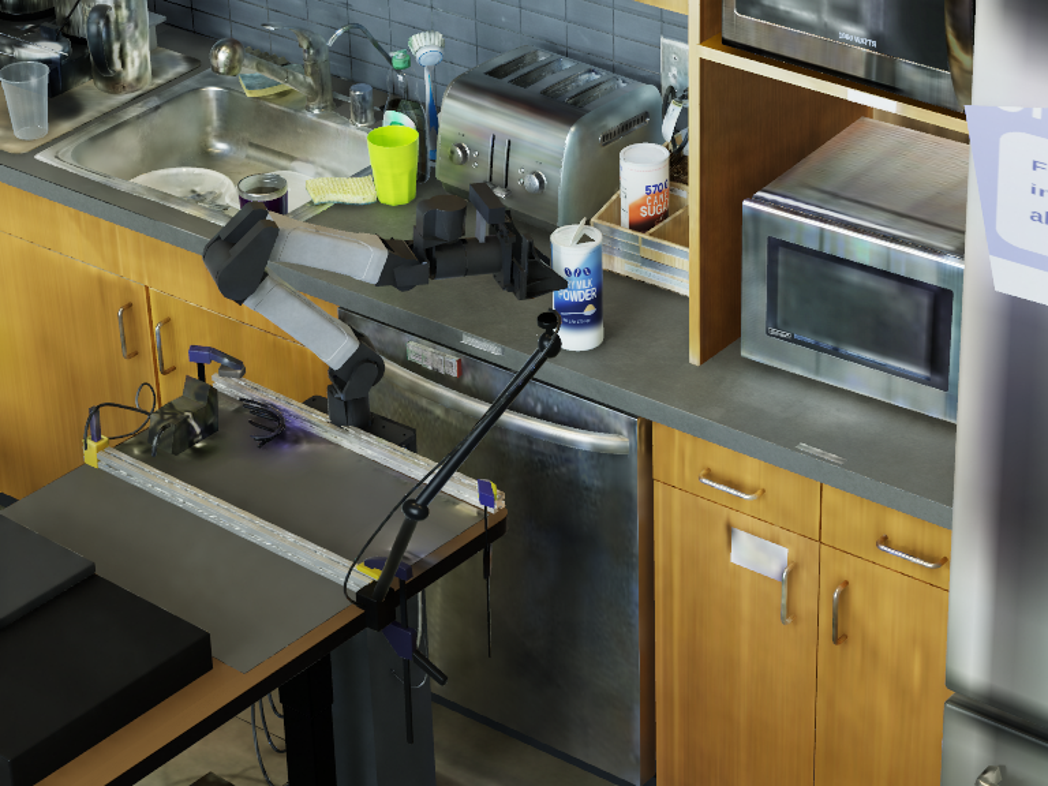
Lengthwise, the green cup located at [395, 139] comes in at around 0.4 ft.
